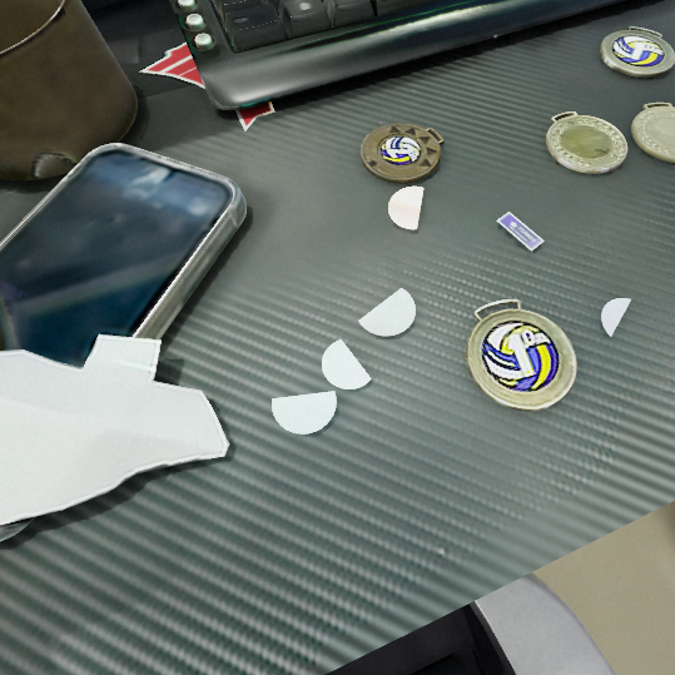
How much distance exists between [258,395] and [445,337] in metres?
0.071

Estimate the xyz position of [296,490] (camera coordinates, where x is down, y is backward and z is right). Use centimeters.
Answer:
(5.0, -10.1, -1.2)

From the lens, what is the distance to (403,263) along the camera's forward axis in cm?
13.4

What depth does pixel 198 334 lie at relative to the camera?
131 millimetres

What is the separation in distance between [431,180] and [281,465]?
0.451 feet

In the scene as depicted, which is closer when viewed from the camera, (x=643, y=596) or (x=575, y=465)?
(x=575, y=465)

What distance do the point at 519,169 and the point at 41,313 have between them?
0.661 feet

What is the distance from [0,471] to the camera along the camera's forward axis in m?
0.100

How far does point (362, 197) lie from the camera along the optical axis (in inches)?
6.00

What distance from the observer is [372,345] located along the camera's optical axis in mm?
120

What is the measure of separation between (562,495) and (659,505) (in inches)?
1.18

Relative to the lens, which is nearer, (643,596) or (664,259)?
(664,259)

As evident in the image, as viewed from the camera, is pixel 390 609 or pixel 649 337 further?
pixel 649 337

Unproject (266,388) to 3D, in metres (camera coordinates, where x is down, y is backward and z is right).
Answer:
(0.020, -0.118, -0.023)

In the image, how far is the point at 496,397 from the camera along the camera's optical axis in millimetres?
102

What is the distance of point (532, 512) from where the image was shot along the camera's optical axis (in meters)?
0.087

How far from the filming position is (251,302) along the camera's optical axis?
13.5cm
